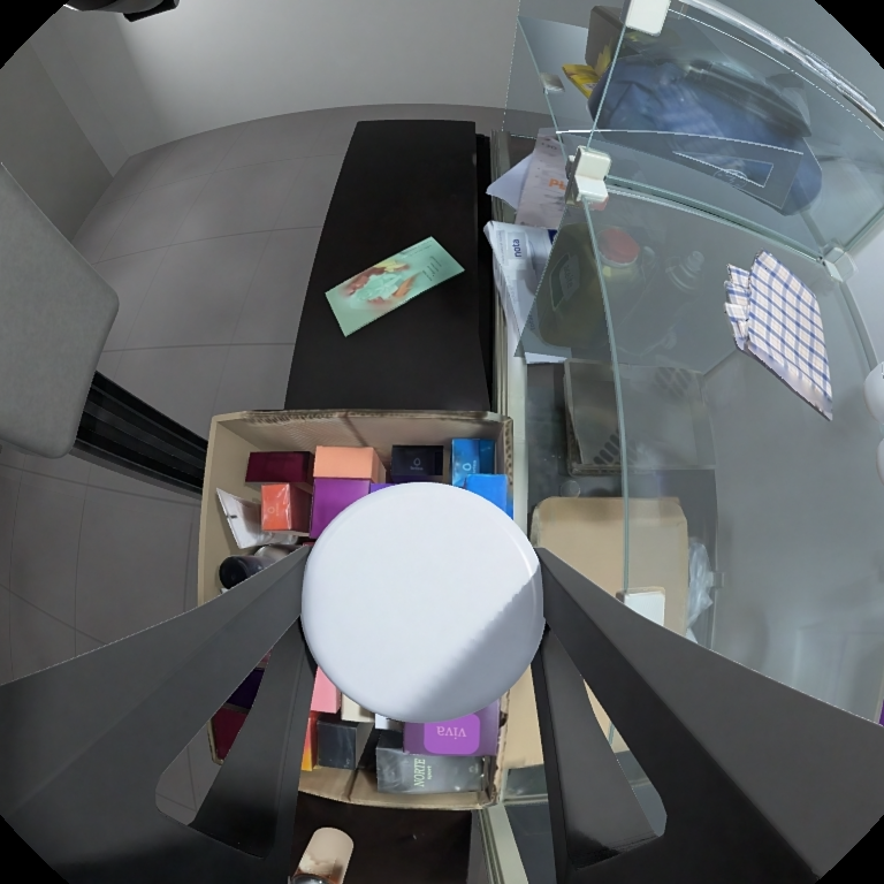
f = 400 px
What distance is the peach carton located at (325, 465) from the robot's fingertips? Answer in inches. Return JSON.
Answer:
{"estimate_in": 12.3}
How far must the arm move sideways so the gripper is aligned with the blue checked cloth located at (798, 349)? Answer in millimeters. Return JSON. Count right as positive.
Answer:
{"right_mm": 258}
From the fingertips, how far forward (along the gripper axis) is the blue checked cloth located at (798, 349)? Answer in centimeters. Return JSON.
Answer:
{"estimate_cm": 14.5}
